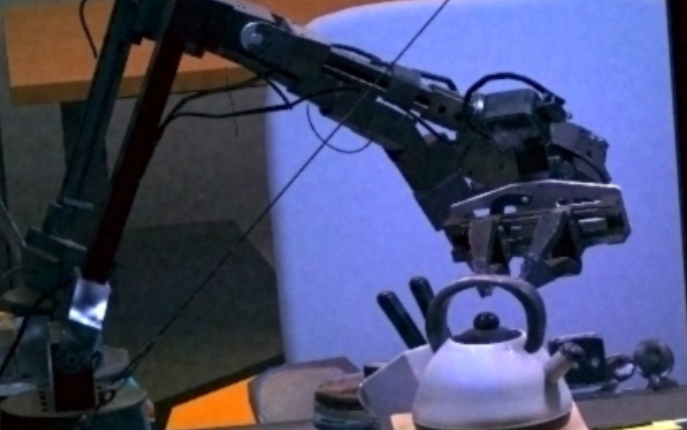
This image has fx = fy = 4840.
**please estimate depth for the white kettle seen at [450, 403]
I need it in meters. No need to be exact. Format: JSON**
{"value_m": 3.8}

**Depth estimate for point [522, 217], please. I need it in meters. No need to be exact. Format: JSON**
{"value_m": 3.9}

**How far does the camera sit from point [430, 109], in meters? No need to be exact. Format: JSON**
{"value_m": 4.0}

